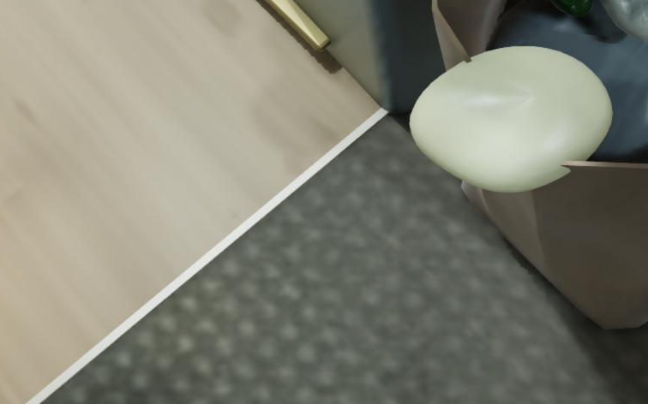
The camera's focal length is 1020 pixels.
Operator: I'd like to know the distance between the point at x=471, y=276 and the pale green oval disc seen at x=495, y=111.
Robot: ~39.5 cm
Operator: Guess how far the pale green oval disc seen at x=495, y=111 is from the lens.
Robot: ~53.7 cm
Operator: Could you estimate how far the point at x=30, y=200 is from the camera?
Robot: ~100.0 cm
